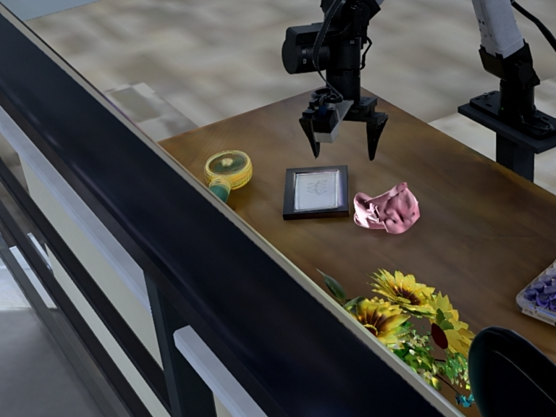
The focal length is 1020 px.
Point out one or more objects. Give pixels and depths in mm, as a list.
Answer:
- pink cloth (393,204): 1612 mm
- potted sunflowers (371,311): 1202 mm

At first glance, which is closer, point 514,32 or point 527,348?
point 527,348

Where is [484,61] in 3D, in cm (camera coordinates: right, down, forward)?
(37.2, -26.4, 184.2)

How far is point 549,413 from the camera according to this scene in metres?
0.90

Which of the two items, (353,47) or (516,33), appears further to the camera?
(516,33)

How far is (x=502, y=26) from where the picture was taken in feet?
5.78

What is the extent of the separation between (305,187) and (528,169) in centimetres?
46.1

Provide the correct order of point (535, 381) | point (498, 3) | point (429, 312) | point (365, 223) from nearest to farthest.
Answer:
point (535, 381), point (429, 312), point (365, 223), point (498, 3)

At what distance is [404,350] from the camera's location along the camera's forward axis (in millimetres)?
1209

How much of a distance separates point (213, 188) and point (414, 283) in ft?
1.84

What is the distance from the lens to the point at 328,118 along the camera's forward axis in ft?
5.23

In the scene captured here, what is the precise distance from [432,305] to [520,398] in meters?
0.32

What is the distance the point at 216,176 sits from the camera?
1.77 metres

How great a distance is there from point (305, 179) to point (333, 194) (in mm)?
77

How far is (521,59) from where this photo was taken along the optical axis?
179.7 centimetres

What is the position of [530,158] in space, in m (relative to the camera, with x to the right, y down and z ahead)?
(0.473, -0.094, 1.916)

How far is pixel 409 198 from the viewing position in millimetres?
1648

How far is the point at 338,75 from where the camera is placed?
1.65 meters
